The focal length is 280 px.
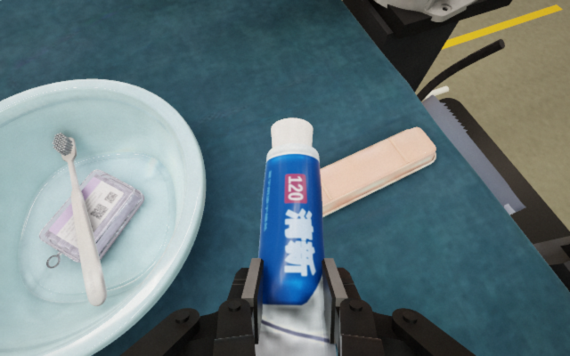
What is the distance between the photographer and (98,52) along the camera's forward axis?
0.410 m

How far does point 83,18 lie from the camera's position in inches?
17.31

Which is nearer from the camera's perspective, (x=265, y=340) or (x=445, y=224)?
(x=265, y=340)

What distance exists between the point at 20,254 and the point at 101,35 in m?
0.326

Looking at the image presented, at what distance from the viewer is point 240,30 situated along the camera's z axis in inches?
16.78

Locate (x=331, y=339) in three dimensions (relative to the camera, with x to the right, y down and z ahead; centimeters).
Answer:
(2.0, 6.9, 11.9)

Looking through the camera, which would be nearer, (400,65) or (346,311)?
(346,311)

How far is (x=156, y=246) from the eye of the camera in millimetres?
292

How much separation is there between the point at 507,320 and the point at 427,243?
0.095m

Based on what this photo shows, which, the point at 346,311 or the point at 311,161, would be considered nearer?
the point at 346,311

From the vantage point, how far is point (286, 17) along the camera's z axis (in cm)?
43.7

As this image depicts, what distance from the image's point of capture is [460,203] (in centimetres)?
31.4

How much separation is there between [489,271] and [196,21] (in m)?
0.507

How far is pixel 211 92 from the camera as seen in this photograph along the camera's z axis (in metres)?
0.379

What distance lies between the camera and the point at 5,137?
11.11 inches

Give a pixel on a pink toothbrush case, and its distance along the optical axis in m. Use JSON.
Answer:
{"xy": [363, 179], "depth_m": 0.302}

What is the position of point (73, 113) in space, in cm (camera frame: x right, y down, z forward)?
(-22.6, -6.9, 29.8)

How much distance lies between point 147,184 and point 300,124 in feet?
0.746
